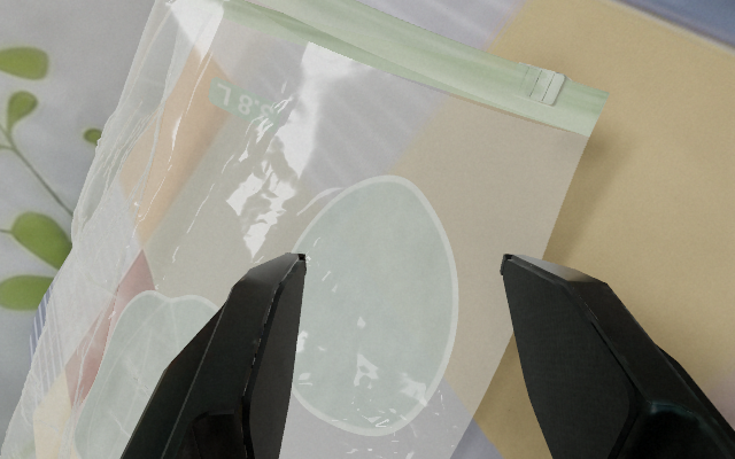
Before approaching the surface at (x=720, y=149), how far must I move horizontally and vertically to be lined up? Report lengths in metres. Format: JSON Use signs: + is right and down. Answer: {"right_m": 0.097, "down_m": -0.015}
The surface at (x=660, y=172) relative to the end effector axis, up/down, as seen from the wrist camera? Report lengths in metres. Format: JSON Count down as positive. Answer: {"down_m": -0.005}
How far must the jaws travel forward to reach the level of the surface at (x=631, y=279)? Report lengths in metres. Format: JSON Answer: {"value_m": 0.026}
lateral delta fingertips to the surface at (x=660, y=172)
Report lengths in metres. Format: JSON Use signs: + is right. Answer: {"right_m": 0.084}
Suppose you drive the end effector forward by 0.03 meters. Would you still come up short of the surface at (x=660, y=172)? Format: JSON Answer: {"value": true}
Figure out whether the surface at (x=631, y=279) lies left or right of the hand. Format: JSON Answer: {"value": "right"}
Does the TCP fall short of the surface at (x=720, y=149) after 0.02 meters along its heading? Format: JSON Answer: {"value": true}
